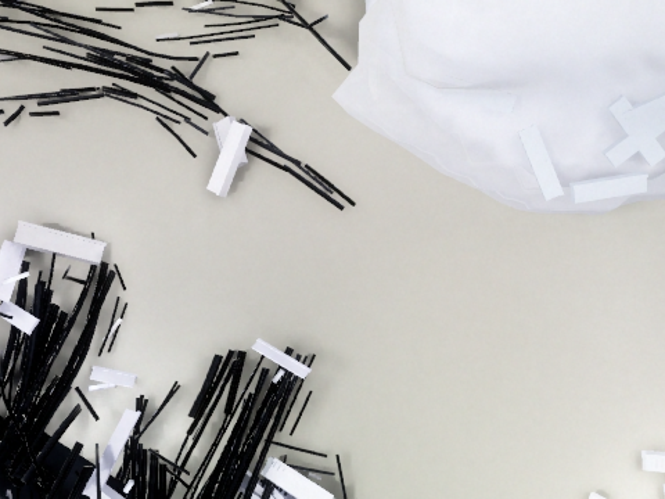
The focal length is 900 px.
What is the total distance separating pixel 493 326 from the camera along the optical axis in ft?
1.193

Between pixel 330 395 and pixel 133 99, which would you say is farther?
pixel 133 99

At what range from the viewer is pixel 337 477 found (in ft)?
1.155

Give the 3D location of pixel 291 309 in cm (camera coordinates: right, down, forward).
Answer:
(-1.7, 2.4, 36.6)

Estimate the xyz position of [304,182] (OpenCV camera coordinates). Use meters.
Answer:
(-0.012, -0.028, 0.375)

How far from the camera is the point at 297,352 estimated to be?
362 millimetres

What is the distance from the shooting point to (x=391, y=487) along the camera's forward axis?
0.351 metres

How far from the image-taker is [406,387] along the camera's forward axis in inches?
14.13

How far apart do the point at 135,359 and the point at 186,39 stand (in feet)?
0.455

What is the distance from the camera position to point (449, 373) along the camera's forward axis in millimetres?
360

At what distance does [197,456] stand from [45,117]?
0.512ft

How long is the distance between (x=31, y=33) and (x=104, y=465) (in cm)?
18.5

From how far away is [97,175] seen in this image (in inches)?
14.89

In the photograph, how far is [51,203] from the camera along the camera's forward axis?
376 mm

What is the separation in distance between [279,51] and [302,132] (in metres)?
0.038

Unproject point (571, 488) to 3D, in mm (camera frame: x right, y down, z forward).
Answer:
(93, 93, 350)

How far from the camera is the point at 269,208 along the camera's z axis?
37.5 centimetres

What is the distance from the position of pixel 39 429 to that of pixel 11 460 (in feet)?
0.050

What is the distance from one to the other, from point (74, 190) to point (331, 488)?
0.161 m
